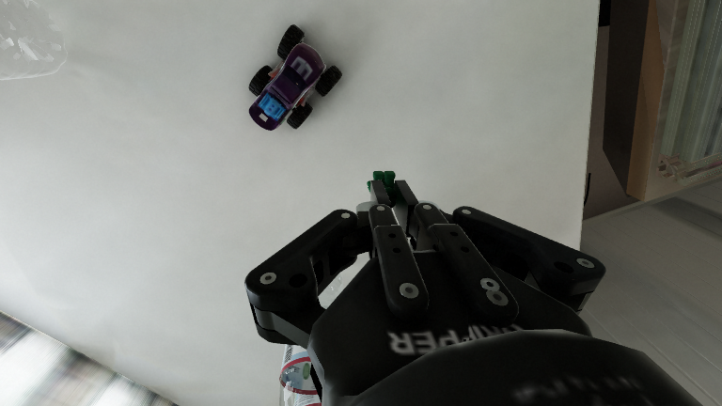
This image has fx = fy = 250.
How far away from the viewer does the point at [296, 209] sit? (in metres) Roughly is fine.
Roughly 0.30 metres from the viewpoint.

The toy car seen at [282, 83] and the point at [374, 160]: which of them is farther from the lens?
It's the point at [374, 160].

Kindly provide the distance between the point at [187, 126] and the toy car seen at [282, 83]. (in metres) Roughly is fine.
Straight line: 0.13 metres.

